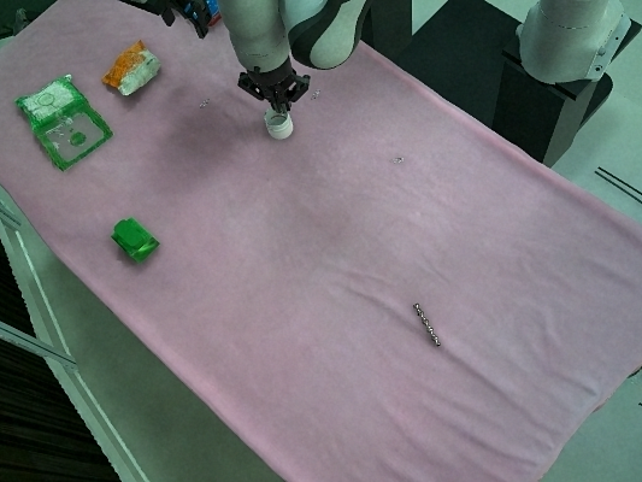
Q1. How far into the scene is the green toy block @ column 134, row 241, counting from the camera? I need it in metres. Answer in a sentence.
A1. The green toy block @ column 134, row 241 sits about 1.21 m away.

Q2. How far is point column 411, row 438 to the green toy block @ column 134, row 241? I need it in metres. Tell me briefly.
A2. 0.59 m or so.

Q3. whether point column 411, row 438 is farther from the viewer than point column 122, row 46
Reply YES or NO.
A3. NO

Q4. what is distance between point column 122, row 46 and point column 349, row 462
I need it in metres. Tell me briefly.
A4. ~0.98 m

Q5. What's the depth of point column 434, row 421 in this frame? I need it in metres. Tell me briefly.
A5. About 1.09 m from the camera.

